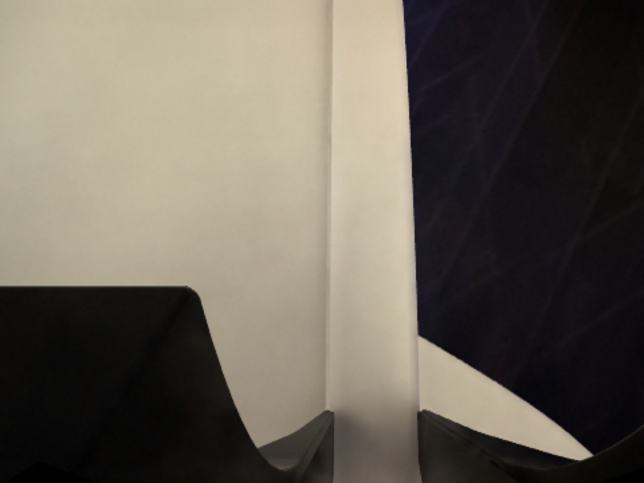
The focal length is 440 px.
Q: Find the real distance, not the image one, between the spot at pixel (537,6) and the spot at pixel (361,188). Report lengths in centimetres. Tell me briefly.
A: Straight line: 125.3 centimetres.
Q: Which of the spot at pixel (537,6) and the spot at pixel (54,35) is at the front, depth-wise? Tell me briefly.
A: I'd say the spot at pixel (54,35).
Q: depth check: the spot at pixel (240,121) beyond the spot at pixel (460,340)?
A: Nope.
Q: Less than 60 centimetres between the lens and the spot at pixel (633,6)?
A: Nope.
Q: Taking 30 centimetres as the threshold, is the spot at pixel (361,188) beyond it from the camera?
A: Nope.
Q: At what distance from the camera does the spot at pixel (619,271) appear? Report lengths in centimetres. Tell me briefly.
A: Looks like 94.9 centimetres.
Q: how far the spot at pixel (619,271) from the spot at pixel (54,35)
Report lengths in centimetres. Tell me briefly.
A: Best guess: 110.0 centimetres.
